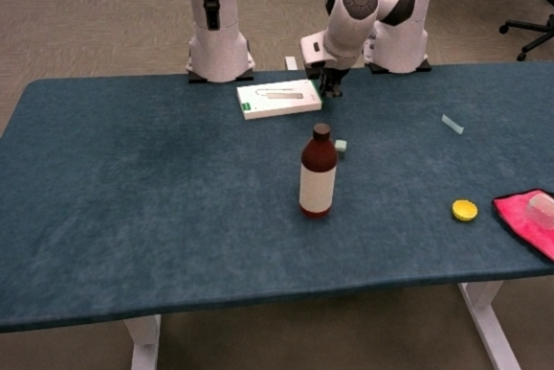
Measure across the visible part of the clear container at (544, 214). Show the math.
True span: about 5.7 cm
Edge pixels: (536, 223), (552, 198)
Span in the image = sqrt((552 - 536)^2 + (223 - 198)^2) = 30 px
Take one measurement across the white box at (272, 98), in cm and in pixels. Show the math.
True span: about 20.3 cm
Edge pixels: (240, 103), (319, 93)
Span in the image = sqrt((319 - 240)^2 + (103 - 93)^2) = 80 px
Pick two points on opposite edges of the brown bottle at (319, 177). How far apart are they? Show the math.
True span: about 6.2 cm
Edge pixels: (300, 177), (334, 178)
Span in the image = sqrt((334 - 300)^2 + (178 - 177)^2) = 34 px
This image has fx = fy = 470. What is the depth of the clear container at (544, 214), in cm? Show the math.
Depth = focal length * true span / span in the image = 470 * 5.7 / 30 = 89.3 cm
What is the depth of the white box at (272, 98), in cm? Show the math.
Depth = focal length * true span / span in the image = 470 * 20.3 / 80 = 119.3 cm
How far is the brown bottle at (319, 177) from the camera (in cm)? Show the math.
Depth = focal length * true span / span in the image = 470 * 6.2 / 34 = 85.7 cm
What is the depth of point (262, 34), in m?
3.00
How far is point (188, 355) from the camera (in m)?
1.48
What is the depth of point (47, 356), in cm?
146.1
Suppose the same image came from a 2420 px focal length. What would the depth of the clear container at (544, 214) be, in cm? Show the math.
Depth = focal length * true span / span in the image = 2420 * 5.7 / 30 = 459.8 cm
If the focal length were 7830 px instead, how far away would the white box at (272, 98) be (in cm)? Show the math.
Depth = focal length * true span / span in the image = 7830 * 20.3 / 80 = 1986.9 cm
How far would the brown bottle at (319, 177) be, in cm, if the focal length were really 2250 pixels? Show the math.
Depth = focal length * true span / span in the image = 2250 * 6.2 / 34 = 410.3 cm
